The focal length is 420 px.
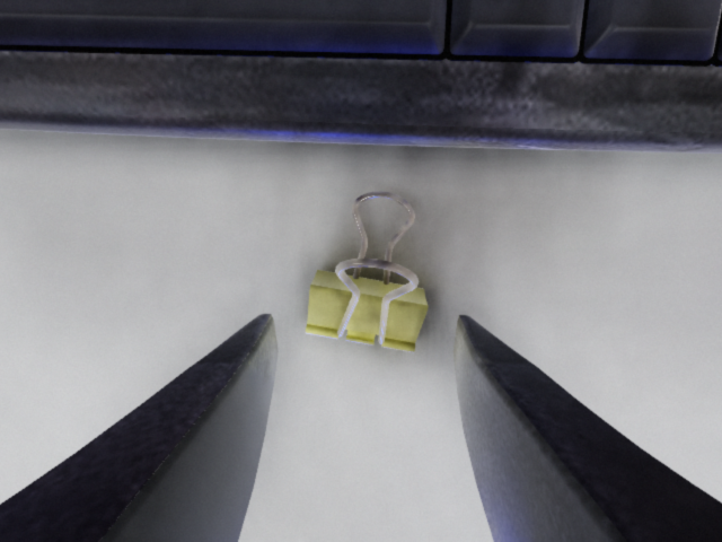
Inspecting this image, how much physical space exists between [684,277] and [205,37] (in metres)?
0.117

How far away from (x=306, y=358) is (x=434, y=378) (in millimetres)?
32

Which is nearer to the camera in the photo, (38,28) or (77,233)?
(38,28)

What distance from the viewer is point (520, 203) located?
99 millimetres

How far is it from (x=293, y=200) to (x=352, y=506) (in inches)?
3.14

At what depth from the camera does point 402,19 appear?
73 mm

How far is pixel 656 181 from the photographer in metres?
0.098

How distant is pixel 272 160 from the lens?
0.098 meters

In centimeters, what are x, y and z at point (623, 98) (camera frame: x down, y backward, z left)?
(-3.3, -7.9, -5.0)

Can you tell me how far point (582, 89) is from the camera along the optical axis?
7.9 cm

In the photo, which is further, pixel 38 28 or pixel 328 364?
pixel 328 364

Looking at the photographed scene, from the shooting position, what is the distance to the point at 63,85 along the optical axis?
0.263 feet

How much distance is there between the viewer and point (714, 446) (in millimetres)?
106

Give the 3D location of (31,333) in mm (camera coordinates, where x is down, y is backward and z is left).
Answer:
(16, -104, 82)

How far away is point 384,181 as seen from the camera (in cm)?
9.9

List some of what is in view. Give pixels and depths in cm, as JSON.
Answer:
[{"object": "yellow clip", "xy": [369, 305], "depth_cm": 9.2}]

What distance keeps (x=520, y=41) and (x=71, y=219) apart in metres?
0.105
